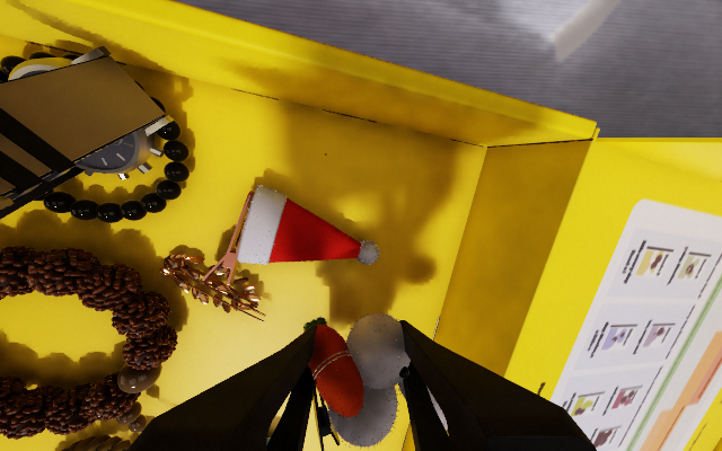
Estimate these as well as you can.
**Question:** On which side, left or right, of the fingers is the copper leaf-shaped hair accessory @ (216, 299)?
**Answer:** left

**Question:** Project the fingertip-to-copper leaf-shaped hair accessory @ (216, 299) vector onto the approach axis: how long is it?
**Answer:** ~0.6 cm

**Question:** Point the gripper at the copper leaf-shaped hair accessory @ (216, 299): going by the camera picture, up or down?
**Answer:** up

